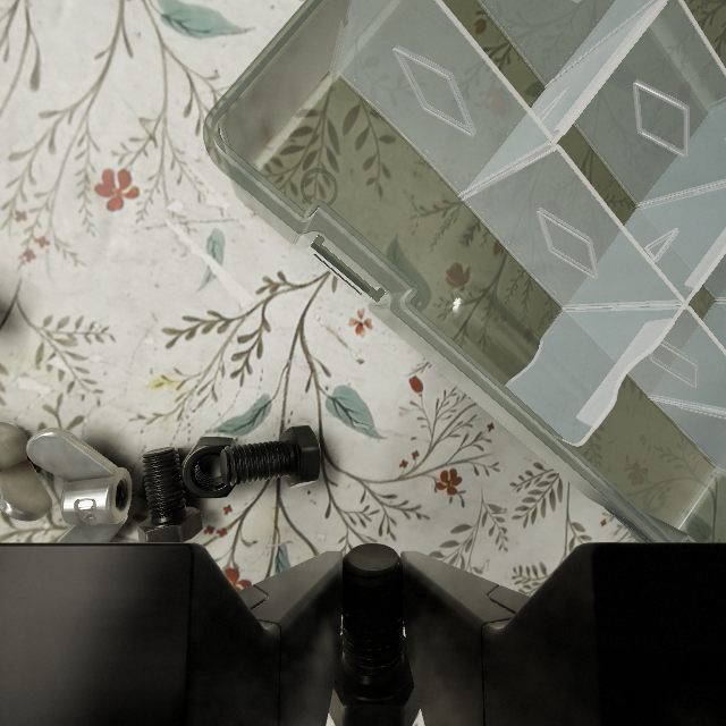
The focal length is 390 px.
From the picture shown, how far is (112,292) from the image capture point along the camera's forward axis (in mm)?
144

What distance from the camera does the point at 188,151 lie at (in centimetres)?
14.5

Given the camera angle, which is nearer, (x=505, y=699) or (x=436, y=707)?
(x=505, y=699)

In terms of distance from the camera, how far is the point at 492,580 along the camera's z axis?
201 millimetres

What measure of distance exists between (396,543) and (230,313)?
129mm

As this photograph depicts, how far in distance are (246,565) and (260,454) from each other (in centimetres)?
6.2

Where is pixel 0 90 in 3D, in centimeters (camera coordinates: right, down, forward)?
(-12.0, -9.0, 13.0)

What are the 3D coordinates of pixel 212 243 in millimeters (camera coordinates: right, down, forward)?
(-58, -46, 151)

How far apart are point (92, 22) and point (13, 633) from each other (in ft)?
0.61

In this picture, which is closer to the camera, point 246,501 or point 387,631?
point 387,631

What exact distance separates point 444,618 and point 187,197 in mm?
155

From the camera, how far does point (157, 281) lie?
14.8 cm

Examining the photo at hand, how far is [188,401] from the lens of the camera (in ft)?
0.51

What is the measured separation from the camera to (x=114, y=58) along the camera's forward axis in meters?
0.14

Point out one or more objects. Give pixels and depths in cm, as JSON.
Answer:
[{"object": "black screw", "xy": [165, 475], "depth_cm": 14.3}, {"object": "silver wing nut", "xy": [83, 491], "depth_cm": 13.3}, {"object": "black nut", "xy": [200, 480], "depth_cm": 15.0}]

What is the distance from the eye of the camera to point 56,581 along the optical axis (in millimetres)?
28

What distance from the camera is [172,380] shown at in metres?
0.15

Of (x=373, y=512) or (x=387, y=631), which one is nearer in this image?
(x=387, y=631)
